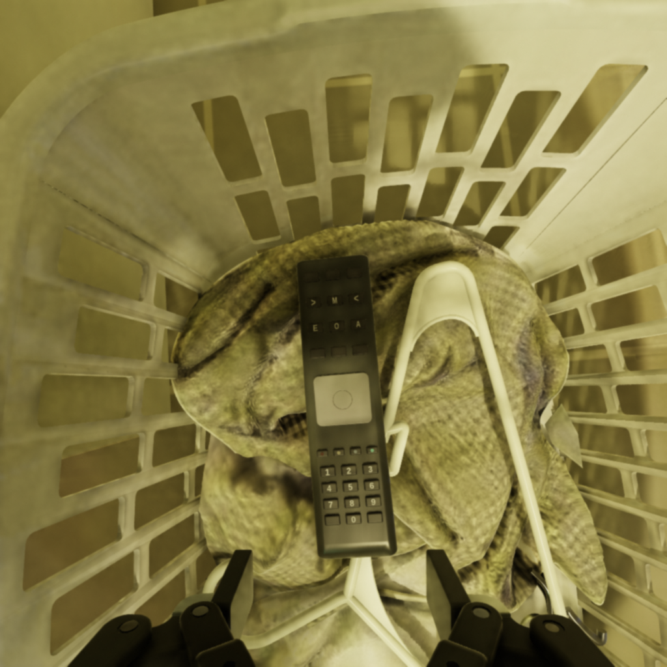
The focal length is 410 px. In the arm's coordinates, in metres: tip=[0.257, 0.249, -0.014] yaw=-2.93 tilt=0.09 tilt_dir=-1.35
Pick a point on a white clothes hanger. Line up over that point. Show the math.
White clothes hanger: at (432, 297)
Where the gripper would land: (337, 506)
Gap right in the image ~ 0.064 m
Gap up in the image ~ 0.133 m
Image right, in the arm's axes = (cos(yaw), sin(yaw)) = (cos(-2.93), sin(-2.93)) = (-0.978, -0.210)
Image up, in the arm's axes = (-sin(yaw), cos(yaw)) = (0.210, -0.978)
Move = gap right * image right + gap up * image up = 0.064 * (-0.978, -0.210) + 0.133 * (0.210, -0.978) = (-0.035, -0.144) m
New position = tip + move = (0.257, 0.249) + (-0.035, -0.144) = (0.222, 0.105) m
Length of the move = sqrt((-0.035)**2 + (-0.144)**2) = 0.148 m
Lined up before the move (within 0.02 m)? 0.148 >= 0.02, so no
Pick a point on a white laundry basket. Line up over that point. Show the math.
White laundry basket: at (137, 150)
Where the gripper would land: (337, 506)
Gap right in the image ~ -0.102 m
Gap up in the image ~ 0.195 m
Image right, in the arm's axes = (cos(yaw), sin(yaw)) = (cos(-2.93), sin(-2.93)) = (-0.978, -0.210)
Image up, in the arm's axes = (-sin(yaw), cos(yaw)) = (0.210, -0.978)
Move = gap right * image right + gap up * image up = -0.102 * (-0.978, -0.210) + 0.195 * (0.210, -0.978) = (0.141, -0.169) m
New position = tip + move = (0.257, 0.249) + (0.141, -0.169) = (0.398, 0.080) m
Length of the move = sqrt(0.141**2 + (-0.169)**2) = 0.220 m
Lined up before the move (within 0.02 m)? 0.220 >= 0.02, so no
